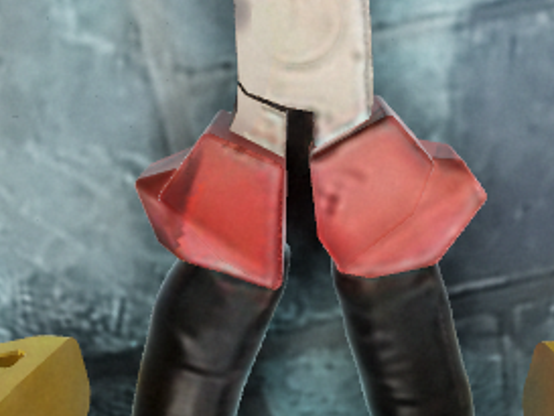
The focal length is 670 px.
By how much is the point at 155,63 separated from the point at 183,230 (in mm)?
27

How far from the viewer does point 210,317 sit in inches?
3.49

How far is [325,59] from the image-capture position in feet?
0.263

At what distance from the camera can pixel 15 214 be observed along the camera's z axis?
104 millimetres

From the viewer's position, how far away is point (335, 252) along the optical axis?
0.276 ft

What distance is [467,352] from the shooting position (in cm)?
10.9

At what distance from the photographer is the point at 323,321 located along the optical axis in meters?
0.108

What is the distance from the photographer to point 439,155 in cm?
8.5

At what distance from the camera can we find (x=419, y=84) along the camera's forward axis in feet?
0.310

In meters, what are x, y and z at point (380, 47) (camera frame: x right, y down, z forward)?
(0.015, -0.023, 0.093)

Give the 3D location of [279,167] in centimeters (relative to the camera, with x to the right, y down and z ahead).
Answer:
(0.0, -0.5, 8.1)
